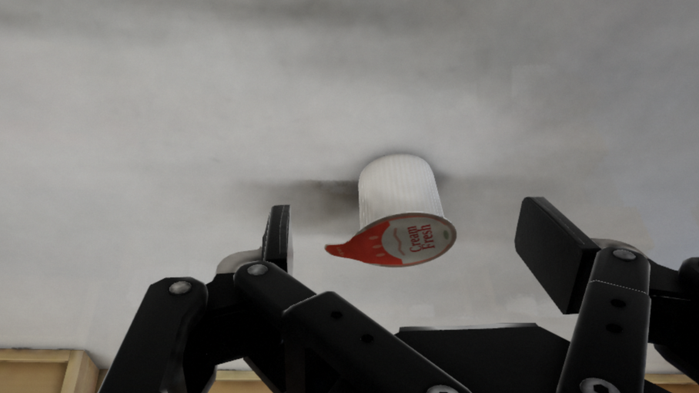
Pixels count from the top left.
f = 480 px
Prompt: Which is closer to the gripper's fingertips, the surface at (x=152, y=178) or the surface at (x=337, y=226)?
Response: the surface at (x=337, y=226)

